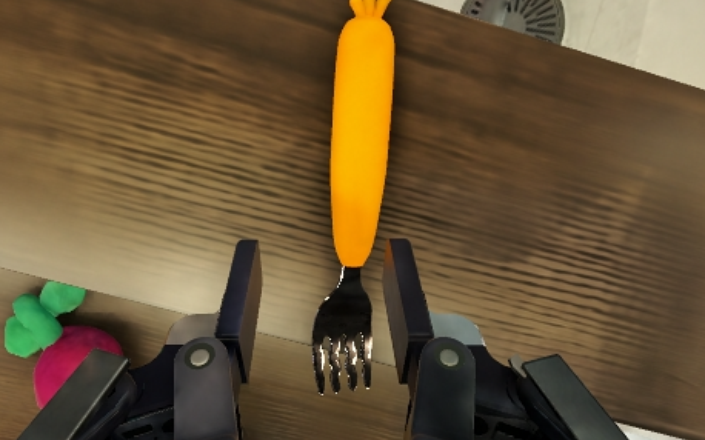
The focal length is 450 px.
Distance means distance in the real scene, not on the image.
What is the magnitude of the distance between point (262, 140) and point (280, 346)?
7.96 inches

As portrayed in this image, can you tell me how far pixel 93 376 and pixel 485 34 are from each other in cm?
16.5

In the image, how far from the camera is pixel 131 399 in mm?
93

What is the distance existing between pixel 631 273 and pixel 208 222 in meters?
0.174

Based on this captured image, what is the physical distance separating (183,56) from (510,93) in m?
0.123

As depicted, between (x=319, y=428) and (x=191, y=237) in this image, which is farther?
(x=319, y=428)

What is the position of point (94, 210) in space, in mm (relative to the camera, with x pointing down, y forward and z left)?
(-4, 168, 101)

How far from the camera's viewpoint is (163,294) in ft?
0.583

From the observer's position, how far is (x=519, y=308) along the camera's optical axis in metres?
0.193

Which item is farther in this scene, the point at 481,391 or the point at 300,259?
the point at 300,259

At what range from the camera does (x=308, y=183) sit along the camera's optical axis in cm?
17.4

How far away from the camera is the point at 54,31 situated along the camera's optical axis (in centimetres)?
15.4

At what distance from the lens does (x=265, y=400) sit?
1.105 ft

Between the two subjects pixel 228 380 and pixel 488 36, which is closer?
pixel 228 380

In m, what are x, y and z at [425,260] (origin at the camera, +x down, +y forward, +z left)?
(0.016, 0.185, -0.029)

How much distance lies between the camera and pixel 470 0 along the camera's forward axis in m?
0.952

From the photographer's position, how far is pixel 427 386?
0.096 meters

